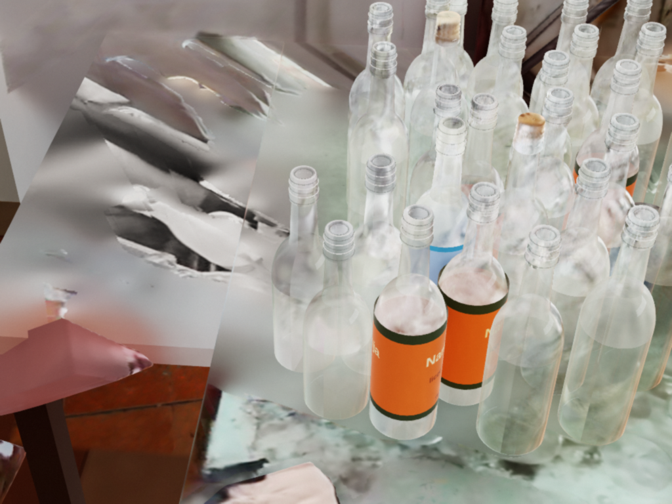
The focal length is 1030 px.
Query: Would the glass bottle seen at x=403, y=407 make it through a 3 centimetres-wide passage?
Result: No
